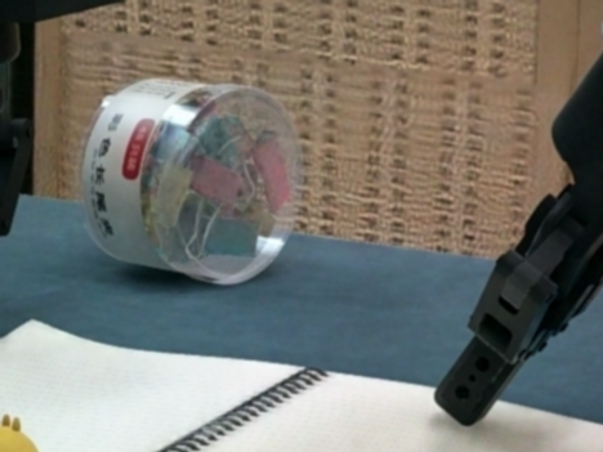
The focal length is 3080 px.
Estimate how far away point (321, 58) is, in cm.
236.5
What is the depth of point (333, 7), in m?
2.350
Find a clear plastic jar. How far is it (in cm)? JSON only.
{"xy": [134, 112], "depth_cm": 155.6}
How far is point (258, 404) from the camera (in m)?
1.308
